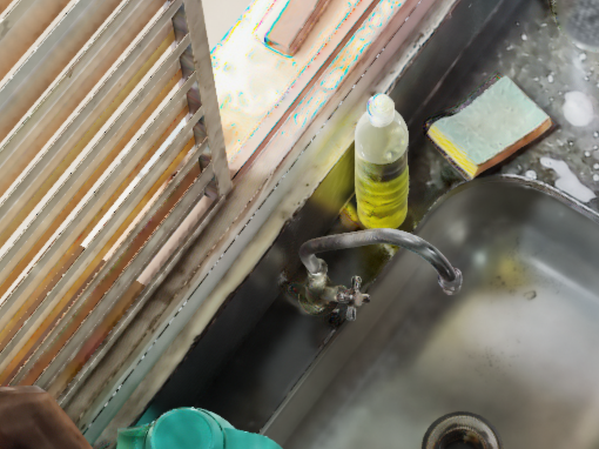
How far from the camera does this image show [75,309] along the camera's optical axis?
1544 mm

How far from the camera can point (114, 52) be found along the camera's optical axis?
4.572ft

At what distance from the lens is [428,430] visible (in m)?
1.945

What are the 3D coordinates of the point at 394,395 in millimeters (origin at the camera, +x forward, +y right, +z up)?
(1958, 103, -187)

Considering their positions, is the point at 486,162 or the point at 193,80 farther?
the point at 486,162

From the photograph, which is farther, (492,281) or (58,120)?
(492,281)

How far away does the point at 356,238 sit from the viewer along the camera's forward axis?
1.659 m

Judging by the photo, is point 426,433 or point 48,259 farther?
point 426,433

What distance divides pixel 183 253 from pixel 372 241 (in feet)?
0.602

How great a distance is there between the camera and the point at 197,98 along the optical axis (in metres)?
1.546

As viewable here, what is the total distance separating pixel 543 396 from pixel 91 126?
0.732 metres

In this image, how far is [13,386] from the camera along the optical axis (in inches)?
59.53

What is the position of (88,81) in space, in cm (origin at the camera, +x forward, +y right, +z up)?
(138.1, -16.2, 11.0)

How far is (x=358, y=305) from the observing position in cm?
179.7

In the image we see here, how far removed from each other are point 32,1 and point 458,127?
792 millimetres

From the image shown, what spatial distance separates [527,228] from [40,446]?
0.711 m

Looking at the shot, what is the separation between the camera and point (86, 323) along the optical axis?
62.23 inches
